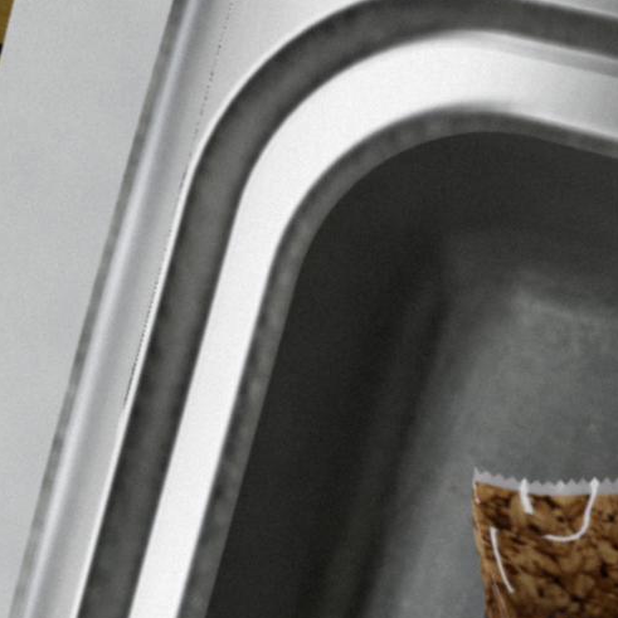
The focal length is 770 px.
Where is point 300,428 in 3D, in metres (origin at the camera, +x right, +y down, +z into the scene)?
(-0.002, 0.037, 0.236)

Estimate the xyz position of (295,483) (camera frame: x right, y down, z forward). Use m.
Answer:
(-0.004, 0.056, 0.245)

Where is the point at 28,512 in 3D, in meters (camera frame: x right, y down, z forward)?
(-0.070, 0.052, 0.204)

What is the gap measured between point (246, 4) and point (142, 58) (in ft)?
0.097

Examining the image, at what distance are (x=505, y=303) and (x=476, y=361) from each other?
0.025 meters

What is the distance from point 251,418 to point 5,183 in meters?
0.083

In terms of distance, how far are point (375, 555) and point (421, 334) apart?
9.0 cm

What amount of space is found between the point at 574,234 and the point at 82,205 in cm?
15.5

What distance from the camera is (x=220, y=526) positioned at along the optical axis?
0.198m

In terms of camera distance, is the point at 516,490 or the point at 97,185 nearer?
the point at 516,490

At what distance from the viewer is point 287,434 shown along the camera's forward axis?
0.227 metres

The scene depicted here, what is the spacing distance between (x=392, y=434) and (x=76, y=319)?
13.6cm

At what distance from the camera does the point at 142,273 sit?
0.640 ft

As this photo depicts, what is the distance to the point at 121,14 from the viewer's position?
0.208m

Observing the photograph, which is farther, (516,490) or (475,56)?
(475,56)

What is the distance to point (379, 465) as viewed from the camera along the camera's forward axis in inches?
11.66

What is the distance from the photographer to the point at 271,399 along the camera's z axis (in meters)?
0.208

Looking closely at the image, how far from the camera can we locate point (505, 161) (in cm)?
21.3

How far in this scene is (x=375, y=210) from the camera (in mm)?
224

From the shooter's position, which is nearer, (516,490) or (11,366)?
(516,490)

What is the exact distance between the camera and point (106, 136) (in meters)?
0.206
